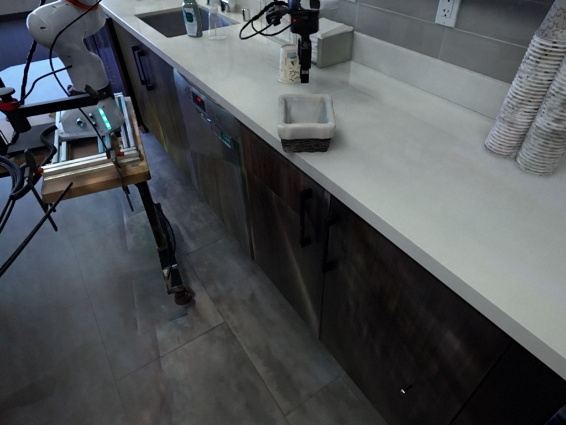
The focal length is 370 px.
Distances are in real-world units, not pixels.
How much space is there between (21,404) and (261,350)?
899 mm

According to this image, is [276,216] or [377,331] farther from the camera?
[276,216]

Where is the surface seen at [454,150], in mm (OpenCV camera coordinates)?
(457, -165, 983)

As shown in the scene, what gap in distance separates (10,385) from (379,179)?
1565mm

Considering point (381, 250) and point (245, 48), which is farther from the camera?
point (245, 48)

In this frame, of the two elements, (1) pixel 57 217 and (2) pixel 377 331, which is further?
(1) pixel 57 217

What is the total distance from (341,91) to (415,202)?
61.0cm

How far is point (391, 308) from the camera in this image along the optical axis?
914 mm

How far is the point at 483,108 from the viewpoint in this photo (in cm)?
111.8

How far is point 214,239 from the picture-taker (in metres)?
1.966

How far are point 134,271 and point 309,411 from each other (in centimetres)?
105.2

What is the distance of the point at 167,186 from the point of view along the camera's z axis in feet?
7.636

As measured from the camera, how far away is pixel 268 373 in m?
1.419

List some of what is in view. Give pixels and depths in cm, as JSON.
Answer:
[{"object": "basket", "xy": [296, 130], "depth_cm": 93.4}, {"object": "grey napkin holder", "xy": [326, 51], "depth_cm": 141.0}, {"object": "dish soap bottle", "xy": [192, 15], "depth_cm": 170.9}]

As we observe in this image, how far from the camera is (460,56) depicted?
1137 mm

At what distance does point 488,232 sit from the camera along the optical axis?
2.469ft

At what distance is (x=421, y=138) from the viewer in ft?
3.392

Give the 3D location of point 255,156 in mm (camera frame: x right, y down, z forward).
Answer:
(-96, -192, 1261)
